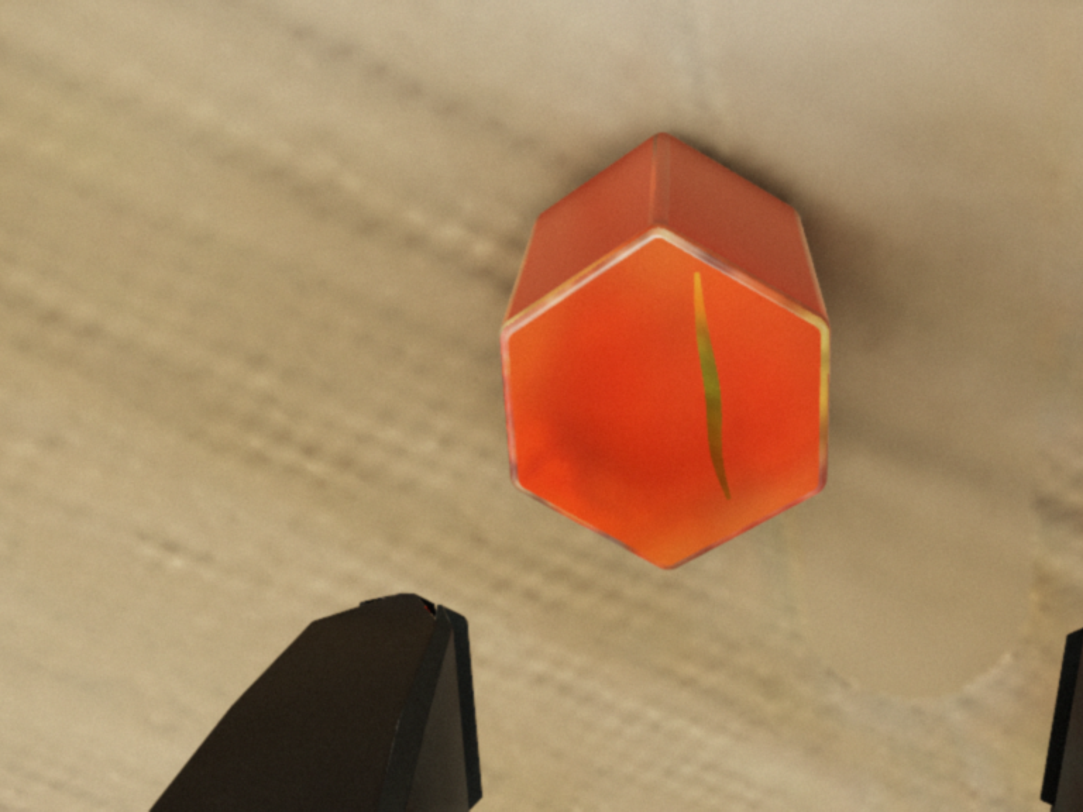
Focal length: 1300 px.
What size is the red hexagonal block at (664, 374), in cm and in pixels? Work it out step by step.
Physical size: about 5.6 cm
Edges: (664, 132), (664, 569)
Size in pixels = 569 - 132 = 437 px
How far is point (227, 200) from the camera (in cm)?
17.9
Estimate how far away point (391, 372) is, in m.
0.191
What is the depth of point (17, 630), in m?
0.211
